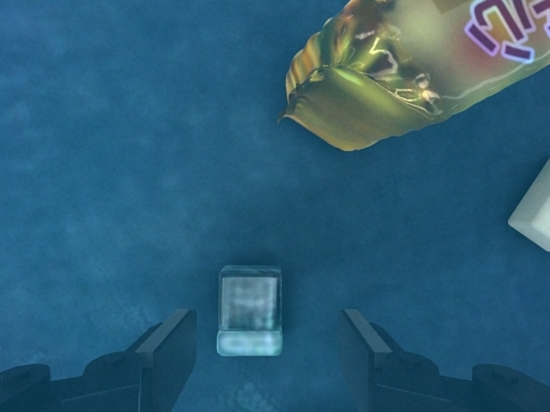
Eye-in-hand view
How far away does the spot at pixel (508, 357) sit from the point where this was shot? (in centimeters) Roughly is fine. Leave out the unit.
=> 15
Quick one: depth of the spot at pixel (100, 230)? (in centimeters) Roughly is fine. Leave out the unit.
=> 14
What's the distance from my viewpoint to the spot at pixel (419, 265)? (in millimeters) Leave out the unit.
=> 146
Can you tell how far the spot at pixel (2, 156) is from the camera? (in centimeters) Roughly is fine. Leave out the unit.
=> 14
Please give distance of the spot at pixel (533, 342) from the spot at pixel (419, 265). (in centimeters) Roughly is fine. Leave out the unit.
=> 7
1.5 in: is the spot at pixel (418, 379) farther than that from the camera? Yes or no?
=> Yes.
